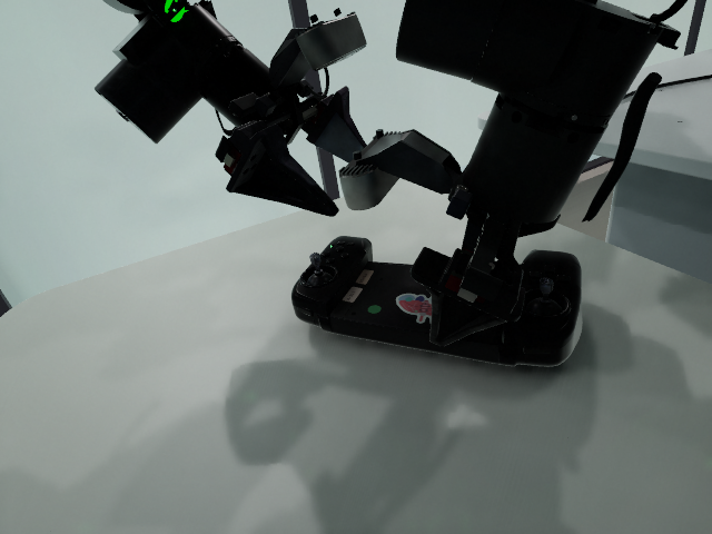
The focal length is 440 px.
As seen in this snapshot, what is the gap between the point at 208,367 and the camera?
345mm

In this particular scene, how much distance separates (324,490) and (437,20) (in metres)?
0.245

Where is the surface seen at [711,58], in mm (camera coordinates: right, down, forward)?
(618, -363, 765)

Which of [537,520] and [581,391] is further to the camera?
[581,391]

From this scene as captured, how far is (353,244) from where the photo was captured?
39.6 centimetres

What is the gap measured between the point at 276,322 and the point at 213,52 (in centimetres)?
22.8

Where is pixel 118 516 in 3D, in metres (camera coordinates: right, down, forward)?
(-0.133, 0.140, 0.246)

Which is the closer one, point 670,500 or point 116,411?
point 670,500

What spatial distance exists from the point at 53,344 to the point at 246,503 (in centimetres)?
27.5

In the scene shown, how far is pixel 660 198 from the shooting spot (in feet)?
1.933

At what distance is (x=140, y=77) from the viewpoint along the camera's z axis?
1.122 ft

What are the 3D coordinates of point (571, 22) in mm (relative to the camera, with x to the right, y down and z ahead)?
(92, -105, 188)

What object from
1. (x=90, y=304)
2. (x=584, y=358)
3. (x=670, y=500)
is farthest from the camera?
(x=90, y=304)

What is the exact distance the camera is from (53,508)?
0.256m

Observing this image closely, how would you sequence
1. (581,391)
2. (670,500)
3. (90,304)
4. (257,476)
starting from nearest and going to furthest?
1. (670,500)
2. (257,476)
3. (581,391)
4. (90,304)

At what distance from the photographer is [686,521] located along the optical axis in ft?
0.673

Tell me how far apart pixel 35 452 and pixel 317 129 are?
1.128 ft

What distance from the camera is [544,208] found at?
0.798 feet

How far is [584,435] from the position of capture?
0.821 ft

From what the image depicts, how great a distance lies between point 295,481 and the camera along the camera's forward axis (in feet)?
0.821

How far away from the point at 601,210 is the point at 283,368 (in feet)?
6.453

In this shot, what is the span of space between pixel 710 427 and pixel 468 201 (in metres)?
0.183

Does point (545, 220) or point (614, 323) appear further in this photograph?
point (614, 323)
